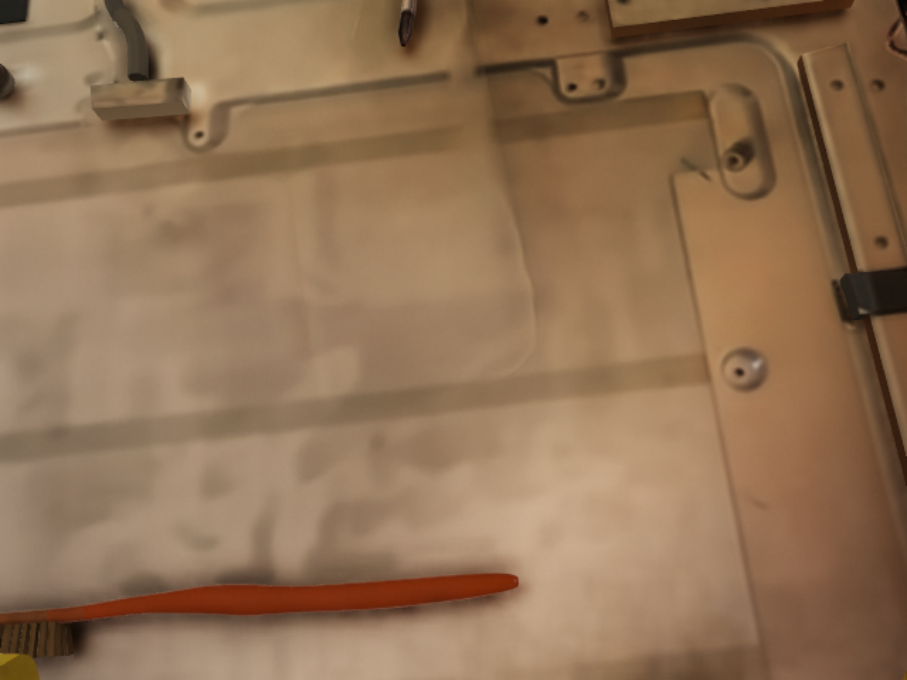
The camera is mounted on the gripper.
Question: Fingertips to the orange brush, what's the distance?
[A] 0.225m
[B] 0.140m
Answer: [A]

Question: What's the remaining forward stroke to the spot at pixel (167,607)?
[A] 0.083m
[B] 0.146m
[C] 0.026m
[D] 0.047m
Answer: [B]

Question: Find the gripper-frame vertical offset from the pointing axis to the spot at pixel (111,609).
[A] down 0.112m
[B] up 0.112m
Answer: [A]

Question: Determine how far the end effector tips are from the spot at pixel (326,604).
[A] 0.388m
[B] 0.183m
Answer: [B]

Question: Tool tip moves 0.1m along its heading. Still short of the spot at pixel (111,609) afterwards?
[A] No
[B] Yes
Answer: [B]

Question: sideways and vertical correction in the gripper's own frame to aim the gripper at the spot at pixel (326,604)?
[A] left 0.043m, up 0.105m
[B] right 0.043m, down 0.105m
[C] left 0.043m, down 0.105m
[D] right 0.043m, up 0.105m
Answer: [C]

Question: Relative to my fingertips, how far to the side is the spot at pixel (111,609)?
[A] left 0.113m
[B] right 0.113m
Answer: [A]

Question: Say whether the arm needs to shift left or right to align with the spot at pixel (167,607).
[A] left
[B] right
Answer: [A]

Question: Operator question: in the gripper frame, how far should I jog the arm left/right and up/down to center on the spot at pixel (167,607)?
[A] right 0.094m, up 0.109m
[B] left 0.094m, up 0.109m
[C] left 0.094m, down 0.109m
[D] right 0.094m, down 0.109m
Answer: [C]

